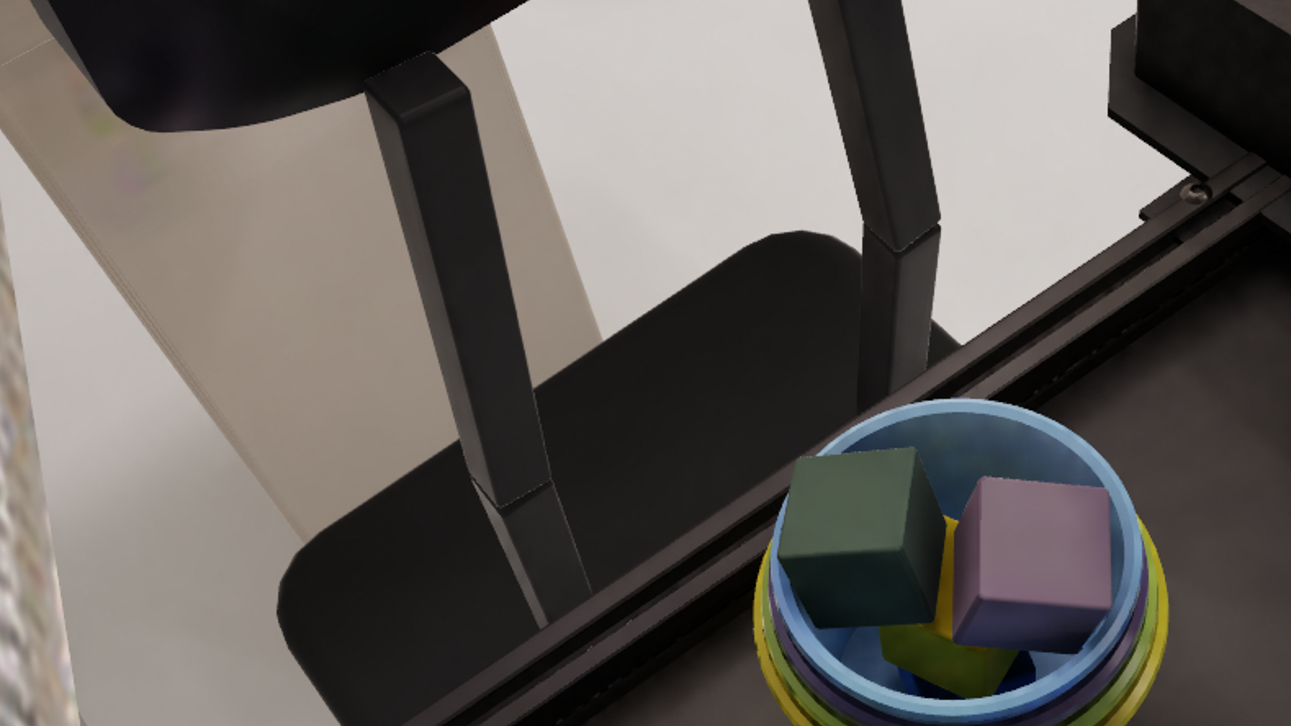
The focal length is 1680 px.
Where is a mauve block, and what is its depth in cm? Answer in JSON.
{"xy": [1025, 591], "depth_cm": 30.5}
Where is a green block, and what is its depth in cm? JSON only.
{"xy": [851, 573], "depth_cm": 31.7}
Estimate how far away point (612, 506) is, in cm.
91.2
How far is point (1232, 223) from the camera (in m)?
0.446
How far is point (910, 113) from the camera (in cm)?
56.4
